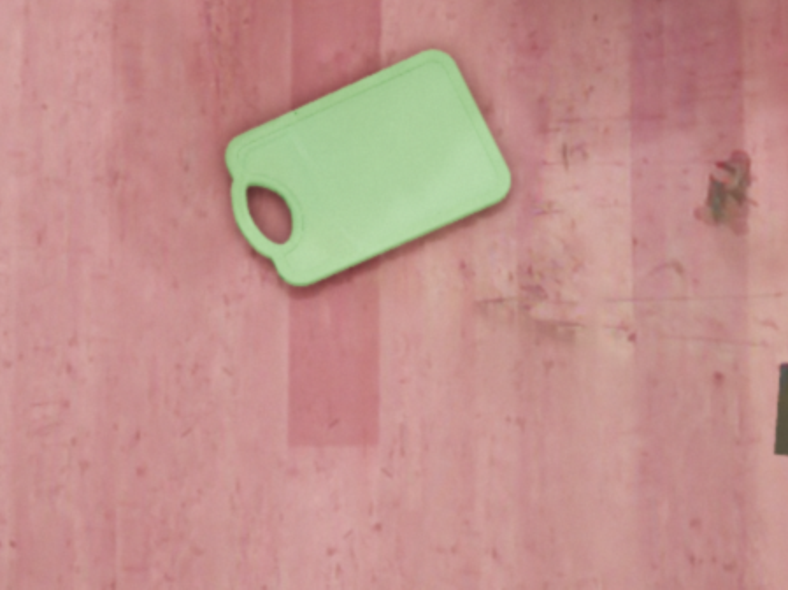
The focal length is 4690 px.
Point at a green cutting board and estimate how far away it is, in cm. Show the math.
Pixel: (430, 153)
Edge pixels: (238, 227), (482, 117)
Apparent span = √((482 - 238)² + (227 - 117)²) = 268 px
Real span ≈ 14.0 cm
Distance = focal length · real span / apparent span = 4690 · 14.0 / 268 = 245.0 cm
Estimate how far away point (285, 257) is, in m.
2.424
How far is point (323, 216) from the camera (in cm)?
243.2
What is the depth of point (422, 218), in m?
2.433
